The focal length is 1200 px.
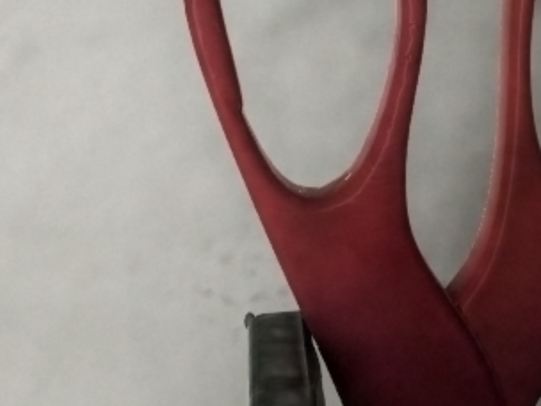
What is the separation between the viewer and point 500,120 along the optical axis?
0.157 m

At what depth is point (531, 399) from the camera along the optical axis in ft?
0.539

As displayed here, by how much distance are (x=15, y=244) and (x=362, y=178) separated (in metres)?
0.092

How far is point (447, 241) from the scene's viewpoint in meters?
0.226

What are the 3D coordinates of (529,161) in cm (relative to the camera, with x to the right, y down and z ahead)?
(3.3, -0.5, 15.4)

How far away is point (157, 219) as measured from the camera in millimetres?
223

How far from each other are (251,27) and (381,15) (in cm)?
2.3

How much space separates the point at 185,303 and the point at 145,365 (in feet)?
0.050

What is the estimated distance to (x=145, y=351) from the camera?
230 millimetres

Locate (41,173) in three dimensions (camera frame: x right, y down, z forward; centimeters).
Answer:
(-4.2, -0.5, 21.9)

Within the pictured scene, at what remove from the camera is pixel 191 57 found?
8.42 inches

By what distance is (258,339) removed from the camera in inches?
6.22

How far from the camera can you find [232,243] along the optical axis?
0.737ft

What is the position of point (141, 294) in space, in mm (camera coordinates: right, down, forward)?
(-25, 17, 227)

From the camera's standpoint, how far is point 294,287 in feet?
0.519
